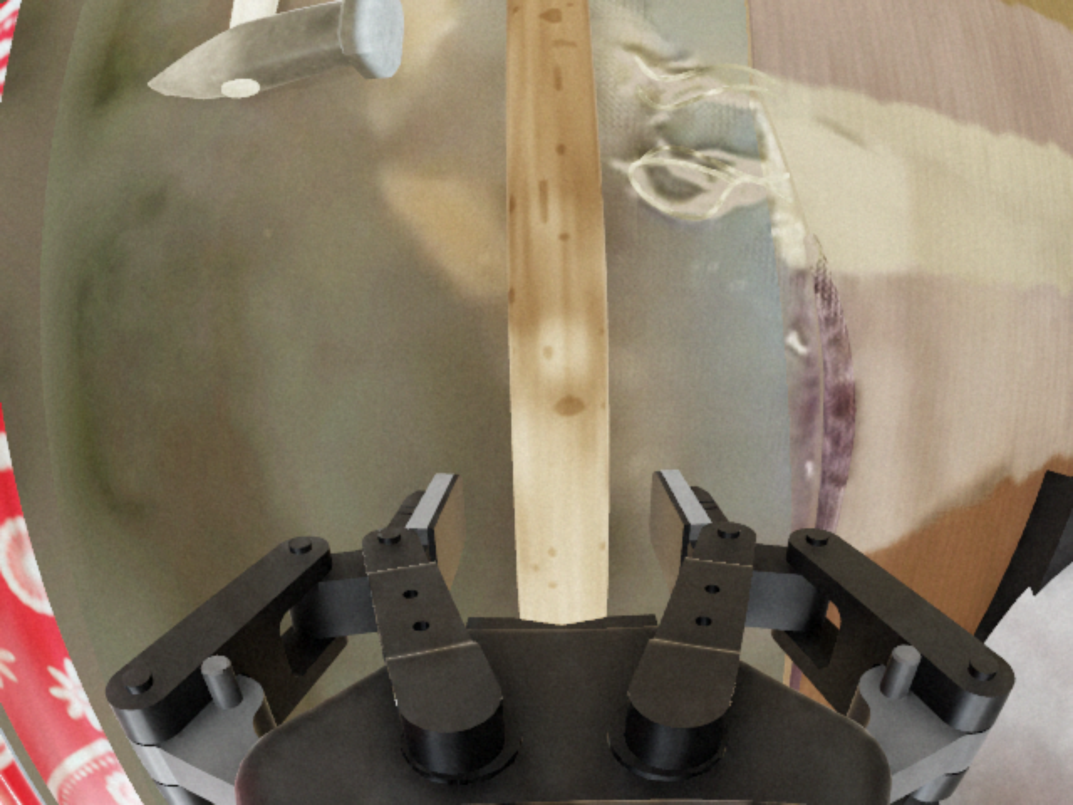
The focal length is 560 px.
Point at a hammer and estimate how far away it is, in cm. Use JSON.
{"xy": [554, 505], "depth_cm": 14.9}
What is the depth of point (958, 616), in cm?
16.8
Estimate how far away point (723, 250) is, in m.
0.163
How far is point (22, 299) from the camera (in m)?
0.140
